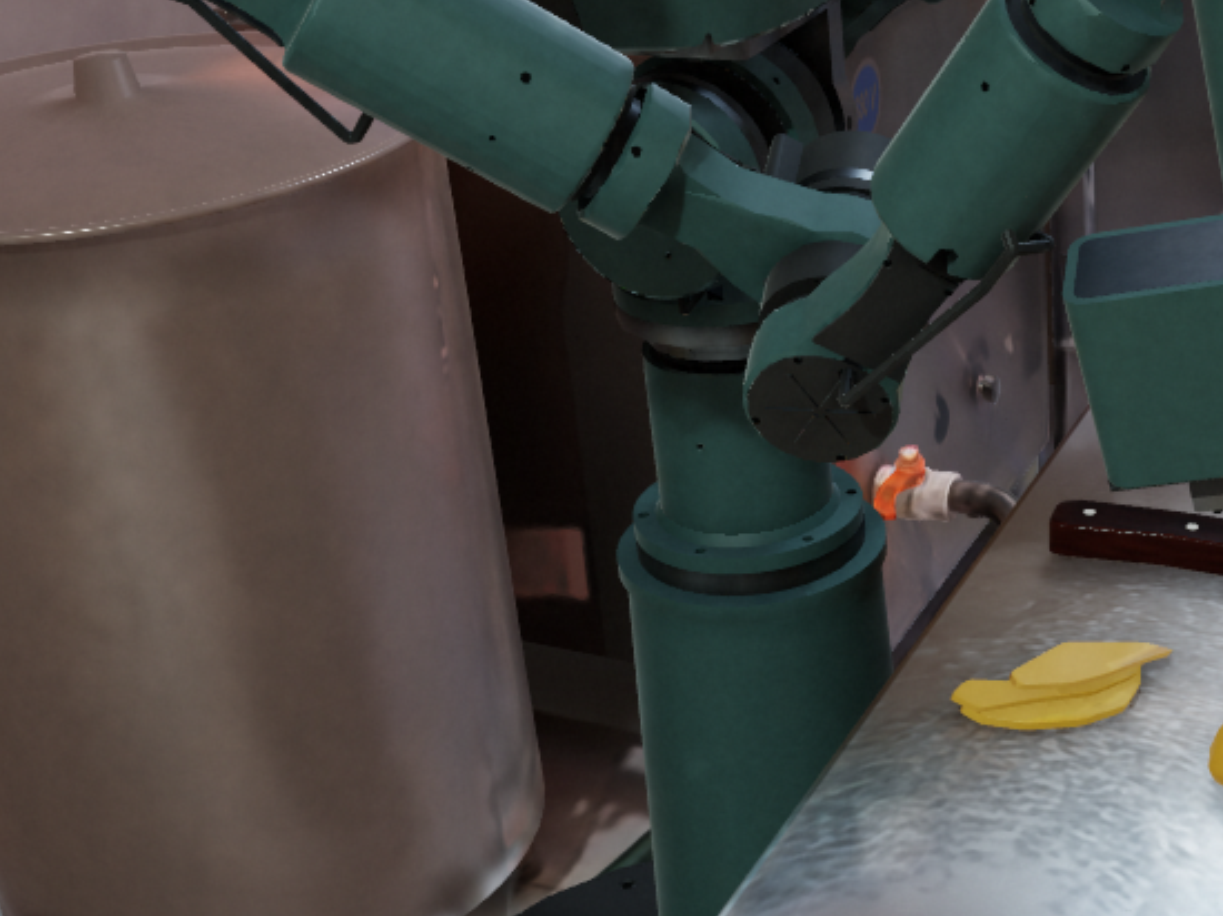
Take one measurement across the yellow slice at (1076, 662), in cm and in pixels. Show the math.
Actual span: about 6.4 cm
Edge pixels: (1012, 671), (1171, 651)
Span in pixels = sqrt((1171 - 1012)^2 + (671 - 651)^2) = 160 px
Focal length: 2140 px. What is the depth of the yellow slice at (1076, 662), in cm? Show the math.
Depth = focal length * actual span / span in pixels = 2140 * 6.4 / 160 = 85.6 cm
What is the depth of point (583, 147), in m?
0.78
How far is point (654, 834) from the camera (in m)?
1.32
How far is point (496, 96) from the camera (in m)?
0.77
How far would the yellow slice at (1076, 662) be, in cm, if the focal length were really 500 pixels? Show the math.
Depth = focal length * actual span / span in pixels = 500 * 6.4 / 160 = 20.0 cm
